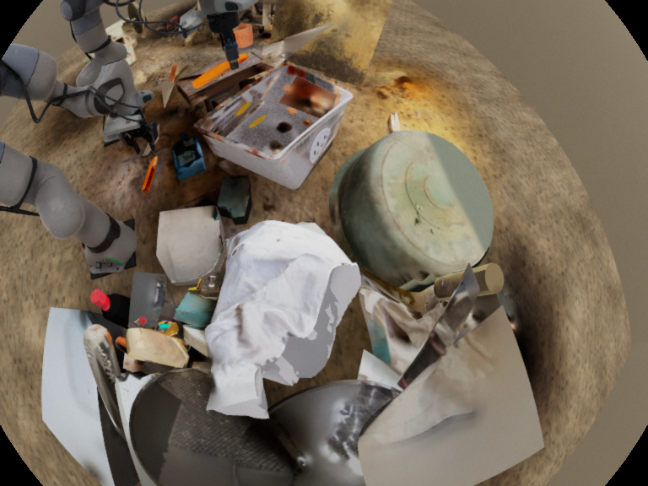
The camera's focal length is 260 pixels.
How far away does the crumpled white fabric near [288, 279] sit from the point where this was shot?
16.4 in
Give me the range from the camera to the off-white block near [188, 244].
26.2 in
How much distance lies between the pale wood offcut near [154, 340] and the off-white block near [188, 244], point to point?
12.2 in
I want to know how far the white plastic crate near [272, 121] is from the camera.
31.8 in
